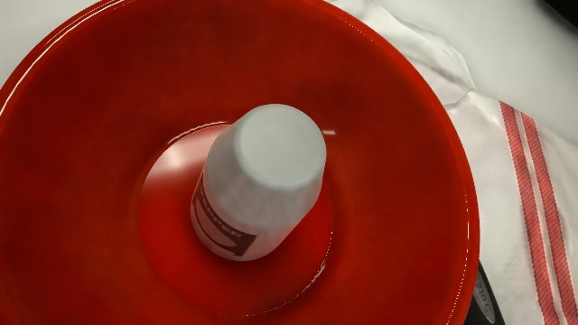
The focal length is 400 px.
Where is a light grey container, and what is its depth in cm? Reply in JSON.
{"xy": [265, 202], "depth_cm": 11.5}
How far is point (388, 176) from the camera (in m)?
0.178
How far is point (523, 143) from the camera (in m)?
0.248
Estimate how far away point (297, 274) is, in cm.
17.4
